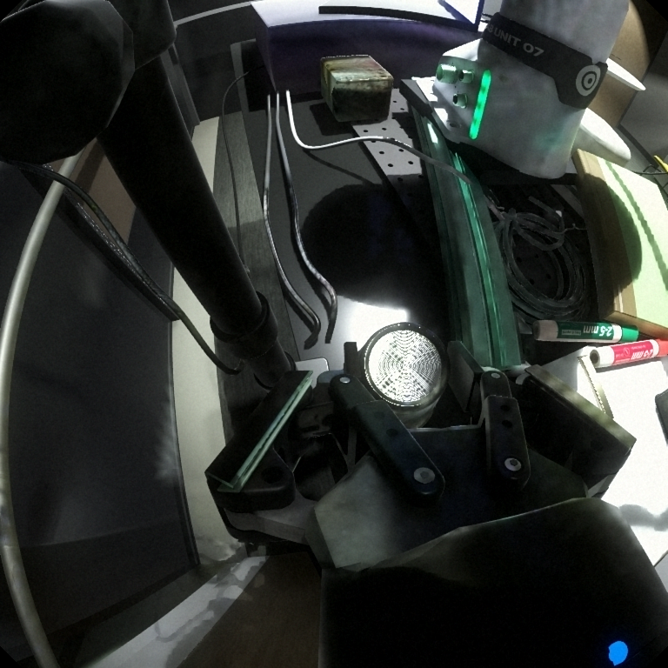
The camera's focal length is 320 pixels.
Relative to the camera, the green marker at (567, 329) sits at a depth of 20.4 cm.
The cable coil at (580, 298) lies at roughly 23.3 cm from the camera.
Looking at the small box at (357, 100) and the point at (362, 381), the camera sits closer to the point at (362, 381).
Depth-wise, the point at (420, 69) exceeds the red marker at (605, 360) by 18.0 cm.
The point at (457, 237) sits deeper in the scene than the point at (431, 339), by 6.6 cm.
